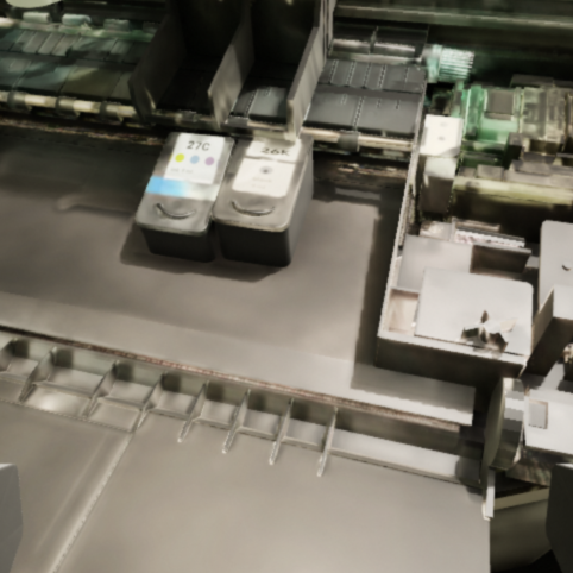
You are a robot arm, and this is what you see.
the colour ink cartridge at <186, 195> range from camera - 270 millimeters
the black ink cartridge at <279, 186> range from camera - 266 millimeters
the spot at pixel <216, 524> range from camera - 204 millimeters
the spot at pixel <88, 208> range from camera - 309 millimeters
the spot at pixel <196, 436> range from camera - 233 millimeters
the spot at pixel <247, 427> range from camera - 246 millimeters
